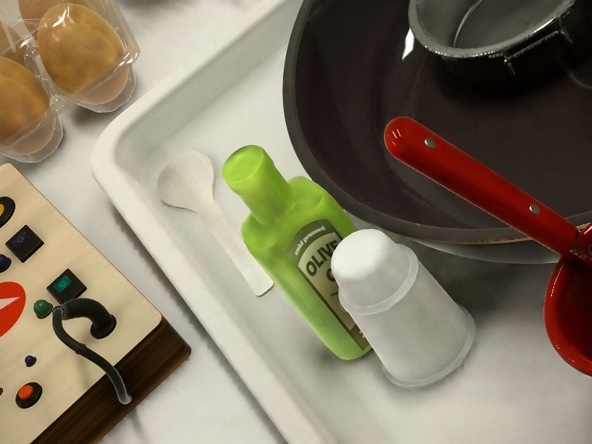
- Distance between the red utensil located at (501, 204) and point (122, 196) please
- approximately 32.1 cm
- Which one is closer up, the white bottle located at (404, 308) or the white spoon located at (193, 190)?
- the white bottle
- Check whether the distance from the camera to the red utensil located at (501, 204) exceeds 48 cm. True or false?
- true
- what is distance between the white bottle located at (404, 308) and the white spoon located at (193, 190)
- approximately 22.6 cm
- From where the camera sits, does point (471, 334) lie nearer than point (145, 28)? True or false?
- true
